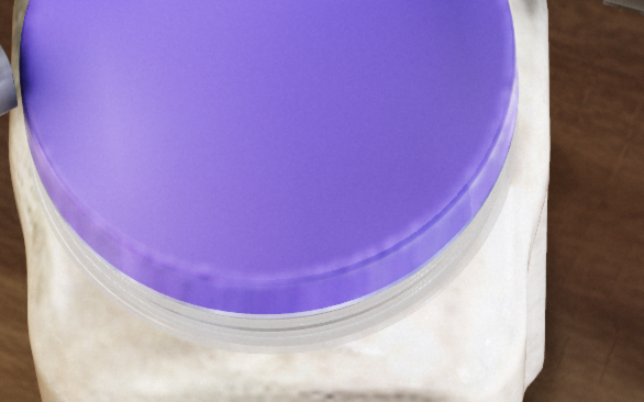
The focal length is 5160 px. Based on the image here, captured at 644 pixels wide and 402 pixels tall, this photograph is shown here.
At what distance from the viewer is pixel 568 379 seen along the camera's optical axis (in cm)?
109.3

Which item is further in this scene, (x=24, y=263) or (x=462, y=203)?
(x=24, y=263)

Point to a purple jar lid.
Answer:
(277,55)

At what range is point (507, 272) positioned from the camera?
0.967 meters

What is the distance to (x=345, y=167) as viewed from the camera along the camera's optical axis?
36.66 inches

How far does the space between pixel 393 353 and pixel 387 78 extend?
0.056 meters

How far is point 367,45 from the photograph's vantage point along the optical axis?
94.1 centimetres

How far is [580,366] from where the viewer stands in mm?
1094

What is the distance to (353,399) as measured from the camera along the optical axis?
3.175 ft

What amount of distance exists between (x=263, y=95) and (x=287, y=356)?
5.3 cm

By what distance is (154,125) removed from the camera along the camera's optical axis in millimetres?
936

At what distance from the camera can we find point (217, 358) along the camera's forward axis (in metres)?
0.961

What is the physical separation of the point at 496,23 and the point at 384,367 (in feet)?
0.229

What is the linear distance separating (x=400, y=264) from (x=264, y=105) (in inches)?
1.50

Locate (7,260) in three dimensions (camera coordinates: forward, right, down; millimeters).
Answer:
(1109, -68, 13)

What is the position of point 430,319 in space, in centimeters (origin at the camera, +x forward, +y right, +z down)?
(96.1, 2.0, 2.2)
